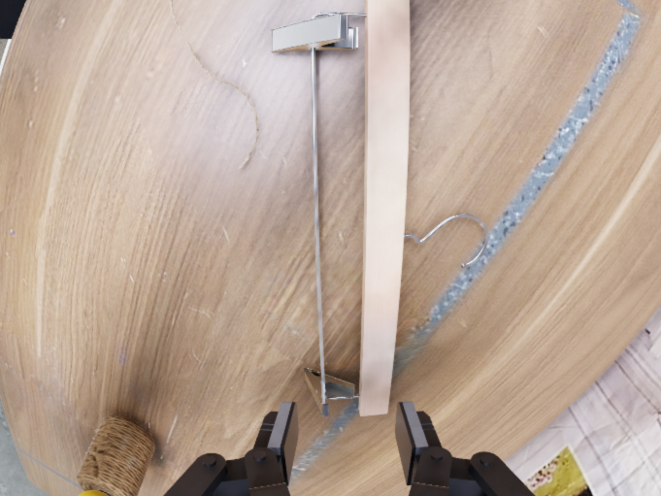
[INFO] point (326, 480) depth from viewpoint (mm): 382
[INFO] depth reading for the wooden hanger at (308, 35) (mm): 182
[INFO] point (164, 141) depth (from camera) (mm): 228
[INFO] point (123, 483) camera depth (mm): 266
